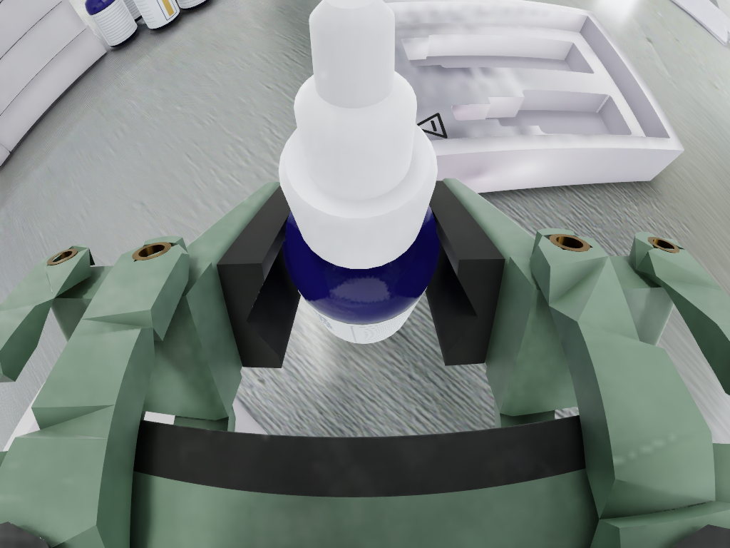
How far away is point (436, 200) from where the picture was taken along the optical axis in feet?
0.262

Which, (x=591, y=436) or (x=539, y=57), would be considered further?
(x=539, y=57)

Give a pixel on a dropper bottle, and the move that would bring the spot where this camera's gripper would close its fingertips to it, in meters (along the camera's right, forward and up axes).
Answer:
(116,11), offset (-0.217, 0.105, 0.215)

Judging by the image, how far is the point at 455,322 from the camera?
0.209 ft

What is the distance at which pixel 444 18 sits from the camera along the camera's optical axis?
0.631 feet

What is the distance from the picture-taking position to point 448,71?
0.592 ft

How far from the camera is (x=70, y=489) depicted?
0.046ft

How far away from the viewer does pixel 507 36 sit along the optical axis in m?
0.192

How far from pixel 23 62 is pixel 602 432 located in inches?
15.06

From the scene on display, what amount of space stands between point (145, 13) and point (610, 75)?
37.3 centimetres

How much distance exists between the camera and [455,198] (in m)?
0.081

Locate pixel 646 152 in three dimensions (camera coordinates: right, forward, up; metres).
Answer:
(0.154, 0.149, 0.066)

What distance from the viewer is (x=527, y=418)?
0.175ft

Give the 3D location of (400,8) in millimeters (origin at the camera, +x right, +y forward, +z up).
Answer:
(22, 183, 164)

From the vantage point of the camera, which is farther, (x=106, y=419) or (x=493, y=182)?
(x=493, y=182)

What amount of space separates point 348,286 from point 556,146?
5.35 inches

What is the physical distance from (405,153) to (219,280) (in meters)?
0.035

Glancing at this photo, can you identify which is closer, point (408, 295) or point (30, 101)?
point (408, 295)
